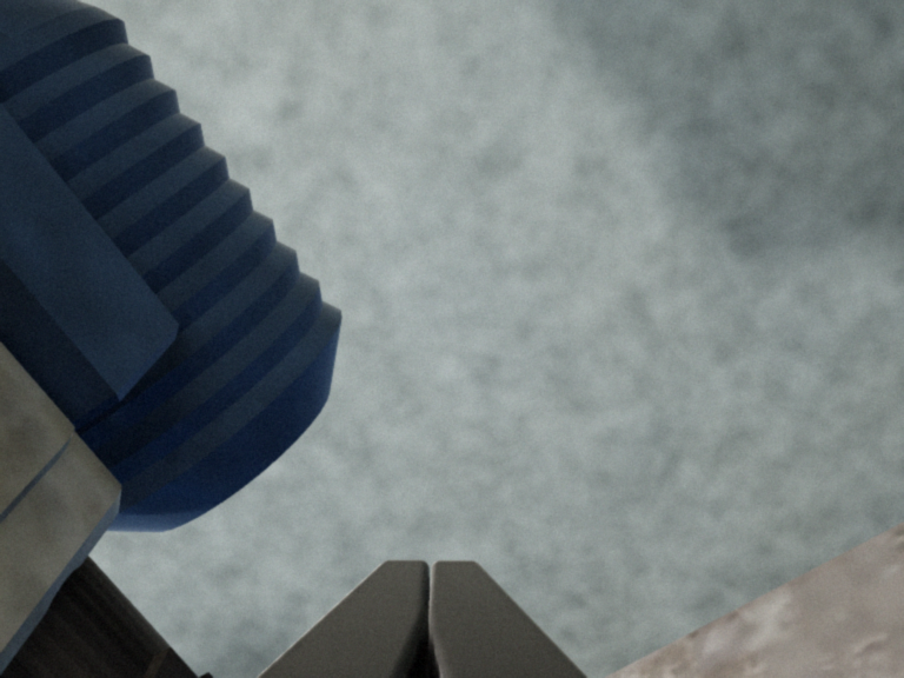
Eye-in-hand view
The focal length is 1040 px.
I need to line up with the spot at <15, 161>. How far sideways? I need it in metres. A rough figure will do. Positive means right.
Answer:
-0.17
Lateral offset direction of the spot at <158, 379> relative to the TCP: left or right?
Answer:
left
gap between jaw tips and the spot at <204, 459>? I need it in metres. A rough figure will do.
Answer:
0.39
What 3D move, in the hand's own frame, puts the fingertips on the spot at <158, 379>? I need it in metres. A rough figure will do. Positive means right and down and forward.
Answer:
-0.13, 0.10, 0.35
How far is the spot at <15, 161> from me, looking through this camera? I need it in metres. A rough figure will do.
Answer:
0.41
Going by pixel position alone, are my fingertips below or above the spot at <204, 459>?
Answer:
Below.
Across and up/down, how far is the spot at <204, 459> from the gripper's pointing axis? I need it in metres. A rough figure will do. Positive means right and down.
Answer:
-0.11, 0.14
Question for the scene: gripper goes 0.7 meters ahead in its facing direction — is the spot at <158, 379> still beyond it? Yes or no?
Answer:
No.
